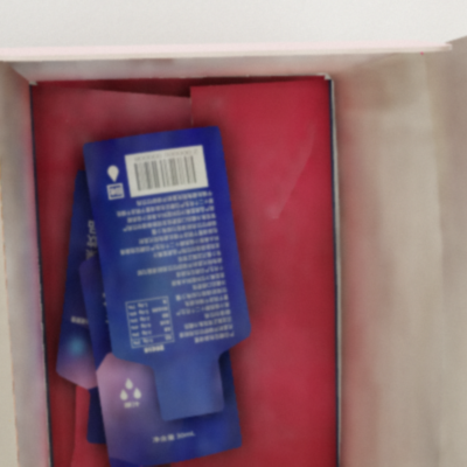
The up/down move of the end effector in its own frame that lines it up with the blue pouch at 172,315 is 9.1 centimetres down.
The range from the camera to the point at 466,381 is 30.3 centimetres.
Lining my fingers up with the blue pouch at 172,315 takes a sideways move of 4.1 centimetres to the left.
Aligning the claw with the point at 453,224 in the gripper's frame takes 7.2 centimetres to the right and 2.1 centimetres down.
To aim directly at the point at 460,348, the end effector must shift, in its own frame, down.
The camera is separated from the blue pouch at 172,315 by 39.5 centimetres.
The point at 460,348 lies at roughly 30.7 centimetres from the camera.
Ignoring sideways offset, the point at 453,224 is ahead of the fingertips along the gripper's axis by 16.3 centimetres.
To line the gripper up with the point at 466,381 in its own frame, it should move 7.6 centimetres to the right and 7.3 centimetres down.
